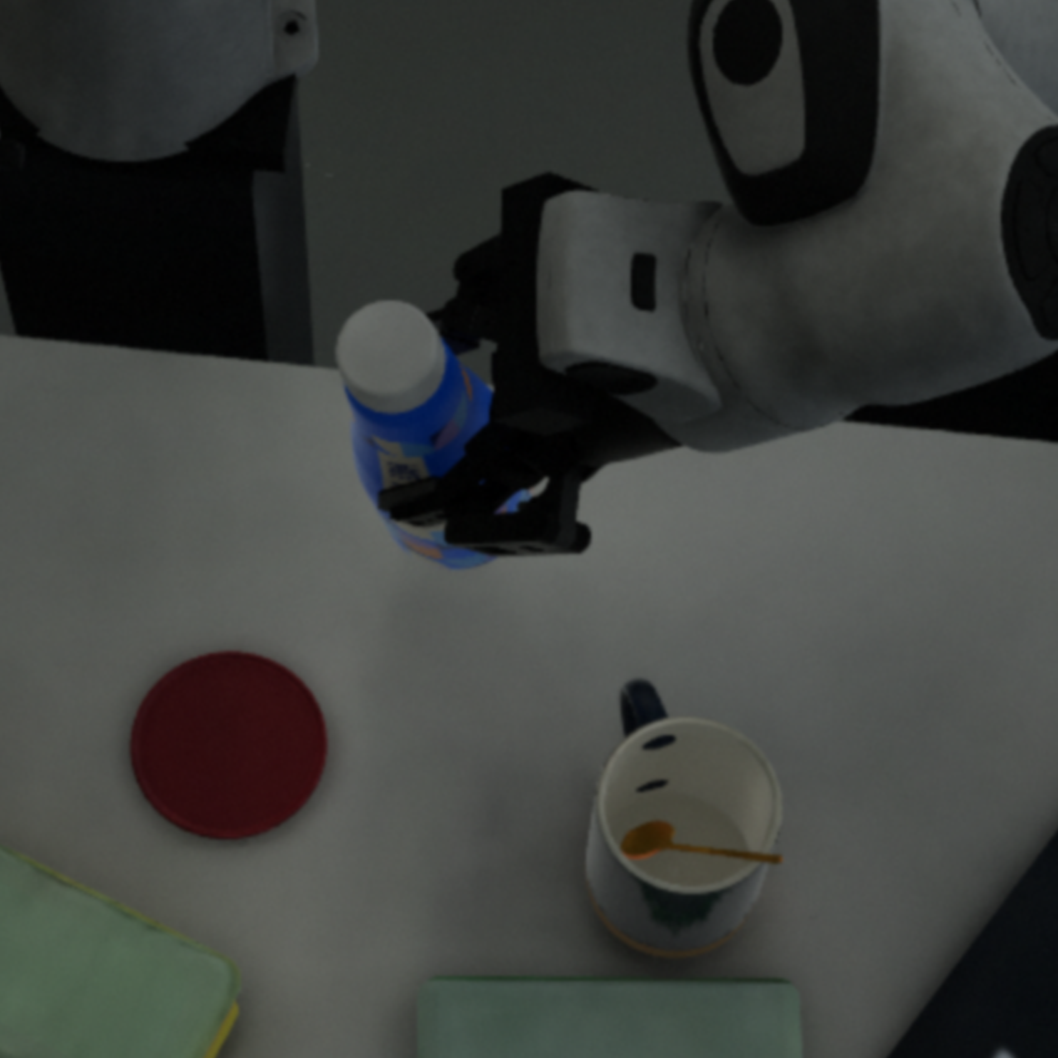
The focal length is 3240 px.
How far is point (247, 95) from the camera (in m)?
1.599
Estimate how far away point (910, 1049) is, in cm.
140.9
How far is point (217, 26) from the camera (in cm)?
154.3
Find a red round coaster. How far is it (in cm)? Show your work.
Position in the image: (204, 723)
Edges: (129, 745), (327, 745)
Apparent size = 327 - 129 = 198 px
Real size ≈ 9.0 cm
Depth = focal length * real size / apparent size = 3240 * 9.0 / 198 = 147.3 cm
